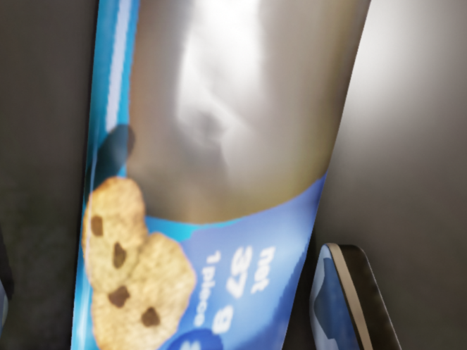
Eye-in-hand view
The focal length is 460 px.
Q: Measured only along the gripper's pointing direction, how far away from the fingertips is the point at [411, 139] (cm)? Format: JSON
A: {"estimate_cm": 1.5}
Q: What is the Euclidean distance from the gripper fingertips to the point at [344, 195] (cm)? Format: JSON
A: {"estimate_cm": 4.1}
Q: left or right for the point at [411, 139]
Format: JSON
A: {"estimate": "right"}
